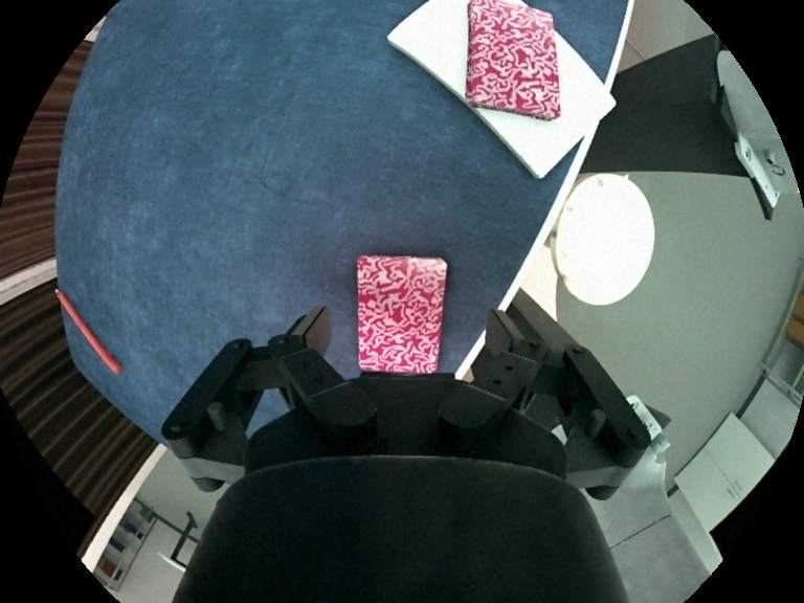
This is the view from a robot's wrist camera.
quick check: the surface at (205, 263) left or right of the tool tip left
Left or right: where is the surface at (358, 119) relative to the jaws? left
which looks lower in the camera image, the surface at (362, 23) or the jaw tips the jaw tips
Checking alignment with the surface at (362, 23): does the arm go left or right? left
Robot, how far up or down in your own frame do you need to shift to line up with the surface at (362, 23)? 7.9 in up
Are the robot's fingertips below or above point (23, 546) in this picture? above
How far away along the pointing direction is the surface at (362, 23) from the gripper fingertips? 1.8 in
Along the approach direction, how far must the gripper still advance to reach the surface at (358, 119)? 1.8 in
